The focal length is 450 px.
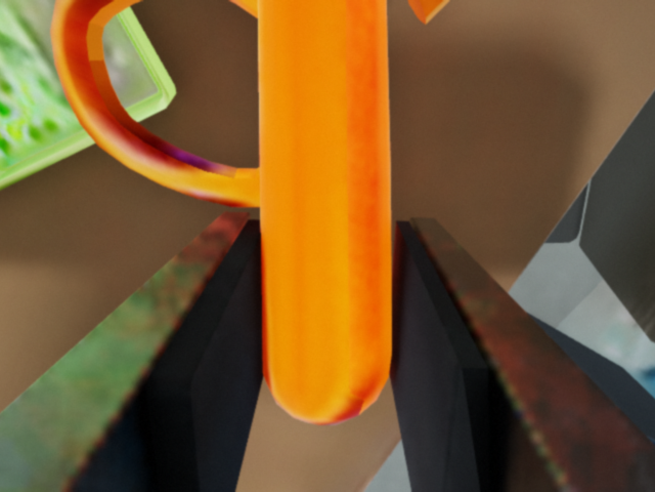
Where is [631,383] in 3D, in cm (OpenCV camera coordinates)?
(62.7, 28.3, 88.9)

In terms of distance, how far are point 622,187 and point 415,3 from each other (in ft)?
1.56

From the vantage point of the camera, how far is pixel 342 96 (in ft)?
0.17

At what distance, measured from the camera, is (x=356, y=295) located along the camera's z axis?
0.191ft

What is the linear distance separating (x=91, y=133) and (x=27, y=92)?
4.6 cm

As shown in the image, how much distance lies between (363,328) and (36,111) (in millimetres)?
85

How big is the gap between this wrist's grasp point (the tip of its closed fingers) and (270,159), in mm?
26

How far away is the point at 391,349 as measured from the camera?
0.07 m

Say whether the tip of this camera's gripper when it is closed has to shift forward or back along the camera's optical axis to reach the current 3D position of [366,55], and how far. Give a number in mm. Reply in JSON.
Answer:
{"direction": "back", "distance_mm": 23}

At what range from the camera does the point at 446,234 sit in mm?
63

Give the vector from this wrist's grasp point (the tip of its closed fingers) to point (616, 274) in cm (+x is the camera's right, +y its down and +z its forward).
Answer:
(30.4, 2.3, 38.2)

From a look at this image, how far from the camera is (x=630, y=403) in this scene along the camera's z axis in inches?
29.41

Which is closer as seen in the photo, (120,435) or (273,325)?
(120,435)

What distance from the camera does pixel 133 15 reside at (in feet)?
0.30

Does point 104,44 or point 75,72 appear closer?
point 75,72

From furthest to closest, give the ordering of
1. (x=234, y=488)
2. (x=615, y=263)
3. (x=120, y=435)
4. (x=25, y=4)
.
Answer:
(x=615, y=263), (x=25, y=4), (x=234, y=488), (x=120, y=435)

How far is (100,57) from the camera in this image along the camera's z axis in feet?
0.20

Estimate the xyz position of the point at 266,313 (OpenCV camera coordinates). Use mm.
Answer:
(-9, 9, 64)

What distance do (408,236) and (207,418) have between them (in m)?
0.04

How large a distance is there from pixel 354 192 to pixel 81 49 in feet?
0.13

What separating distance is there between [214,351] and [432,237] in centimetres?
3.4

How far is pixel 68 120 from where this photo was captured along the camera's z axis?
0.318 ft

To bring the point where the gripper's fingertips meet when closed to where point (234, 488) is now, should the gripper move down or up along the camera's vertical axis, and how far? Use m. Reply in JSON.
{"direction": "down", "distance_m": 0.020}

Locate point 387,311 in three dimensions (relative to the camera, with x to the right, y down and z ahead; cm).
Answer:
(0.9, 0.9, 6.4)

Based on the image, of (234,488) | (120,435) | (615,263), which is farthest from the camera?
(615,263)

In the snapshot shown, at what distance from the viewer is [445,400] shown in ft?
0.12

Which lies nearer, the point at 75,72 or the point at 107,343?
the point at 107,343
